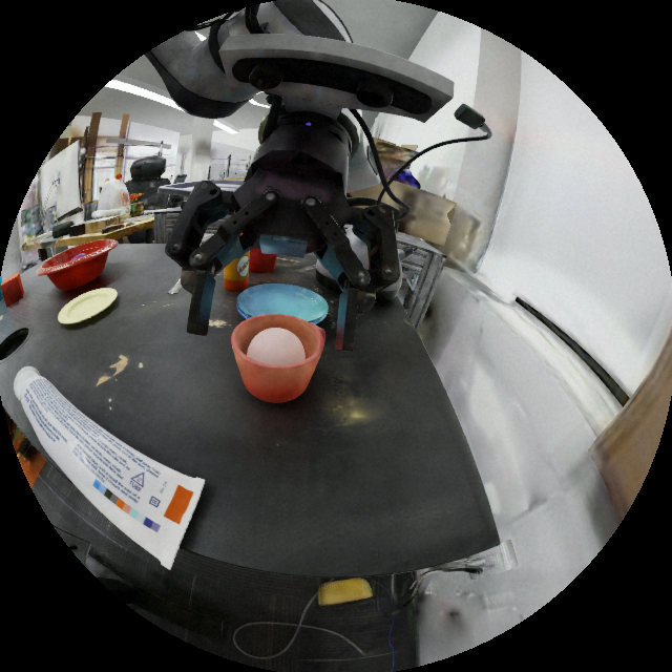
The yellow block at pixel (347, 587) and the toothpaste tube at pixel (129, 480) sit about 75.0 cm from each other.
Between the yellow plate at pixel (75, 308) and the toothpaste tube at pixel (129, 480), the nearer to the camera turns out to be the toothpaste tube.
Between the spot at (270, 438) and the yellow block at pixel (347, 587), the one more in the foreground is the spot at (270, 438).
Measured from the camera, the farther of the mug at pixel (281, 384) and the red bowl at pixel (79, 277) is the red bowl.
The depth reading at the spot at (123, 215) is 58.5 cm.
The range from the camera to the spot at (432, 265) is 49.9 cm.
